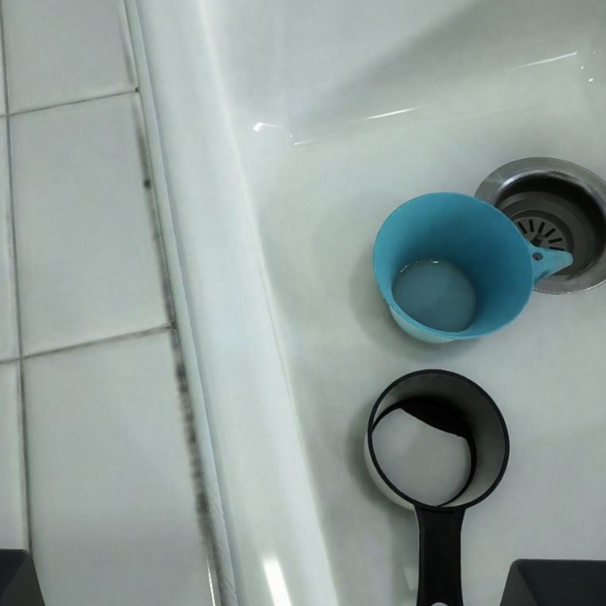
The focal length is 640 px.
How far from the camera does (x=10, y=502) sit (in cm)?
21.1

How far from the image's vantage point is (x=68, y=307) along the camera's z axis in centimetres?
23.6

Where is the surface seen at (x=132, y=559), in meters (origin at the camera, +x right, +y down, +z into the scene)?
(-0.054, 0.081, 0.205)

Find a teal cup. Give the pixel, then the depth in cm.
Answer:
[471,271], 44.6 cm

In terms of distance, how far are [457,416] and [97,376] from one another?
0.860 ft

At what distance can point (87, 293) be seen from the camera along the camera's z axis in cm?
23.8

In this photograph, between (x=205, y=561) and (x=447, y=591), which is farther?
(x=447, y=591)

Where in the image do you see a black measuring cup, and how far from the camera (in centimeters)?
[453, 410], 41.8 centimeters

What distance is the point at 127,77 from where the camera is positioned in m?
0.274

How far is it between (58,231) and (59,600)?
13.1 centimetres

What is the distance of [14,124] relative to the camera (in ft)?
0.872

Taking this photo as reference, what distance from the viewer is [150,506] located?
211mm

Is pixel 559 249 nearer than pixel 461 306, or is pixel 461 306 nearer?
pixel 461 306

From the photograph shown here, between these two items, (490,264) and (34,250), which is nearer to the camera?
(34,250)

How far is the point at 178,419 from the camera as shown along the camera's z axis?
0.221m

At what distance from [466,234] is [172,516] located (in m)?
0.289

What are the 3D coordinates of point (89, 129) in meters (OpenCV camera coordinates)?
(-0.089, -0.072, 0.264)

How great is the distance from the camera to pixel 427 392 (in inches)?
16.04

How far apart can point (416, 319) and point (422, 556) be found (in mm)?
158
